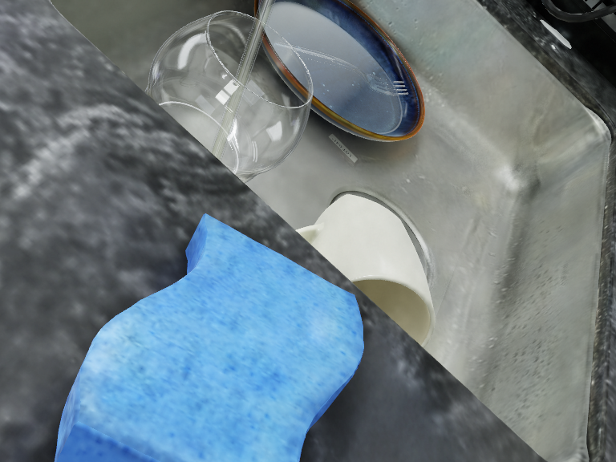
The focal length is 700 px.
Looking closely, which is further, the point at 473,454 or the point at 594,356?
the point at 594,356

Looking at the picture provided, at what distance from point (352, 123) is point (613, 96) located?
358 mm

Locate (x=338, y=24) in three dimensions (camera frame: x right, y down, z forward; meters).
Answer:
(0.035, -0.234, 0.794)

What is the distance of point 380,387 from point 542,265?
0.380 m

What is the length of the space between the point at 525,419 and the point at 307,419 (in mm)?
298

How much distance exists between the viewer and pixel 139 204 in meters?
0.287

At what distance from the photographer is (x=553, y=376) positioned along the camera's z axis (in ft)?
1.578

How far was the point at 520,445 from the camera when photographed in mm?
344

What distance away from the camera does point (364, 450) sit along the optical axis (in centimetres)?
28.2

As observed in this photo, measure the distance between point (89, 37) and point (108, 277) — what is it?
0.297m

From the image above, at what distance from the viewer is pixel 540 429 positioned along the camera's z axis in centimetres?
44.5

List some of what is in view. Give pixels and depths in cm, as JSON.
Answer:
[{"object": "blue sponge", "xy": [251, 383], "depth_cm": 21.5}, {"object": "clear straw", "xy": [244, 71], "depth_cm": 52.0}, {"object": "clear plastic fork", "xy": [317, 55], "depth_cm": 70.7}]

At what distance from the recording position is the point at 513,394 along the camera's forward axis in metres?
0.505

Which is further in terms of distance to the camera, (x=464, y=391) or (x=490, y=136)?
(x=490, y=136)

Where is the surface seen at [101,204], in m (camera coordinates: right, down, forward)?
(-0.081, -0.011, 0.275)

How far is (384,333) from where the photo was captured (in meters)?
0.332

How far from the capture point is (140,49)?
0.570 metres

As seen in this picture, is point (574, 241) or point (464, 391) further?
point (574, 241)
